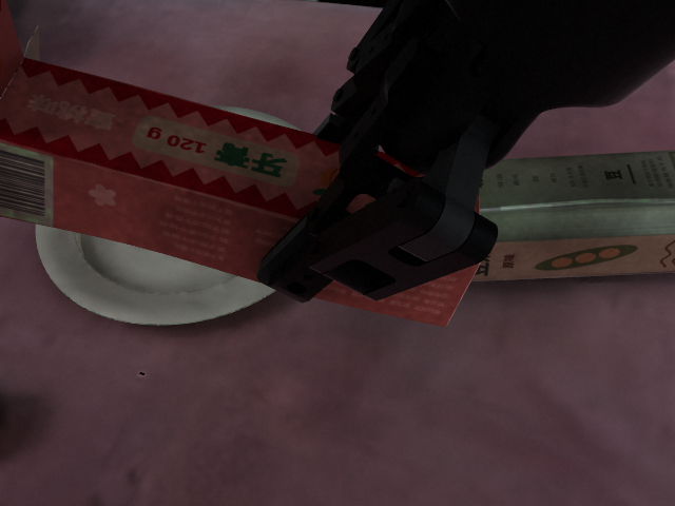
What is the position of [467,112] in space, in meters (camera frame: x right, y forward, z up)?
(0.032, 0.196, 0.035)

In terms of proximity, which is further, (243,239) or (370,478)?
(370,478)

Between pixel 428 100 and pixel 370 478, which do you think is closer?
pixel 428 100

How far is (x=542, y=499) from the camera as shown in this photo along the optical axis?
356 mm

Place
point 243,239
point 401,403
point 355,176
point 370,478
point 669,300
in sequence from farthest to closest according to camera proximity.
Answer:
point 669,300, point 401,403, point 370,478, point 243,239, point 355,176

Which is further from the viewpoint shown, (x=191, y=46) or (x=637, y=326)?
(x=191, y=46)

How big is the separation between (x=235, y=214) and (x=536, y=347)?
205 millimetres

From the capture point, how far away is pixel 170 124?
0.279 m

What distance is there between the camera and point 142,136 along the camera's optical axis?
0.895ft

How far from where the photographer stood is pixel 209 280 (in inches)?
17.70

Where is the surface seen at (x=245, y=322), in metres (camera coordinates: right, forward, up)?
(-0.050, 0.432, -0.038)

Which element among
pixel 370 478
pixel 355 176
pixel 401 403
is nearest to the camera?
pixel 355 176

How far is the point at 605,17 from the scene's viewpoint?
173 mm

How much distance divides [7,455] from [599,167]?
330 mm

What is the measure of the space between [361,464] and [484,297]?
0.117m

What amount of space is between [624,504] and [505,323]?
0.354 feet

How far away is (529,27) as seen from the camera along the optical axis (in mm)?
179

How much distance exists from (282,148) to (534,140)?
27.0 centimetres

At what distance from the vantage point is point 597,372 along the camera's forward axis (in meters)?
0.396

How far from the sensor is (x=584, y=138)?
50.7 cm

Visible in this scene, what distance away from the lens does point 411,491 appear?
363mm

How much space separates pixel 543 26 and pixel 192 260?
0.155 meters

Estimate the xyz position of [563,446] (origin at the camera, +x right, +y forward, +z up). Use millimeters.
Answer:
(106, 372, -91)
